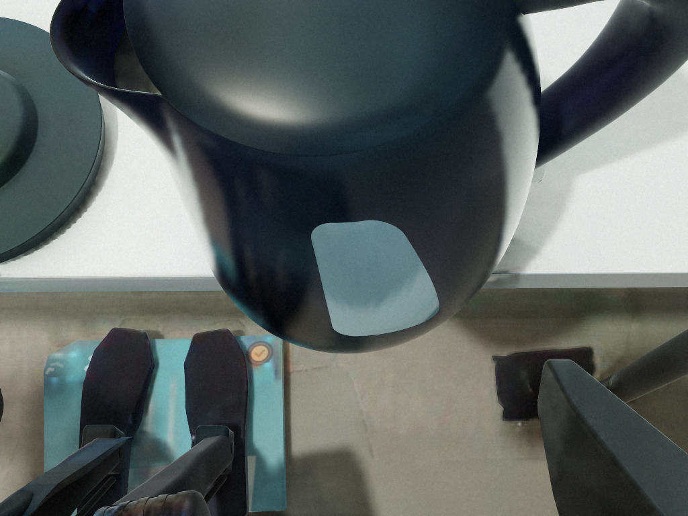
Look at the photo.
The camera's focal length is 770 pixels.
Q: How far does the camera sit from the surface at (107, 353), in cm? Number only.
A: 108.9
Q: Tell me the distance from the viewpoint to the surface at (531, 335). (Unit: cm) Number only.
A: 116.9
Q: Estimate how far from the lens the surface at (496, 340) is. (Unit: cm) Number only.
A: 116.6
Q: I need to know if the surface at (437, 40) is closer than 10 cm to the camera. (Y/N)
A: N
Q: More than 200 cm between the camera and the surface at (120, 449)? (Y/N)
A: N
